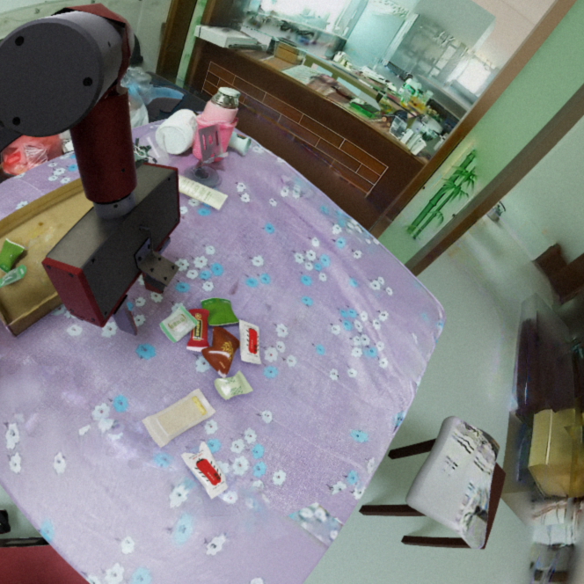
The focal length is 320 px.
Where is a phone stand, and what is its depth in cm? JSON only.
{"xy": [200, 177], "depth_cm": 64.1}
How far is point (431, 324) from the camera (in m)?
0.69
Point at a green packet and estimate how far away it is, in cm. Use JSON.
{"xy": [220, 317], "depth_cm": 49.2}
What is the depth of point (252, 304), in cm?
55.0
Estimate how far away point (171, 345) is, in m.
0.47
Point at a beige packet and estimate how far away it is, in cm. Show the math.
Position in the image: (178, 418)
Edge pixels: (171, 405), (187, 430)
Size in the image = sqrt((187 - 171)^2 + (430 - 405)^2) = 30 px
Real size ≈ 3.9 cm
Distance from the camera = focal length * real size / size in the image = 320 * 3.9 / 30 = 41.6 cm
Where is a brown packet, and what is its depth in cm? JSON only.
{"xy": [222, 340], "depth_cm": 47.7}
